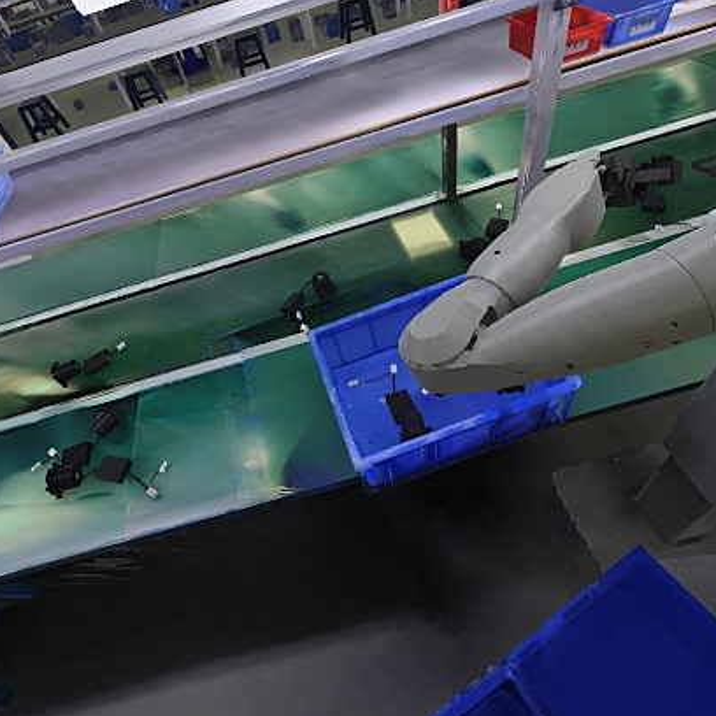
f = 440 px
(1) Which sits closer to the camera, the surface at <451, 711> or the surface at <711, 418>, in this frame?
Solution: The surface at <451, 711>.
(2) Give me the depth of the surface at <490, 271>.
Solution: 678 millimetres.
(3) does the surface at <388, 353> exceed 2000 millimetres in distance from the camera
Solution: Nope.
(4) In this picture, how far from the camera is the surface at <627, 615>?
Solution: 1136 millimetres.
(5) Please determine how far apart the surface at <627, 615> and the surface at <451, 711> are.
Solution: 521 millimetres.
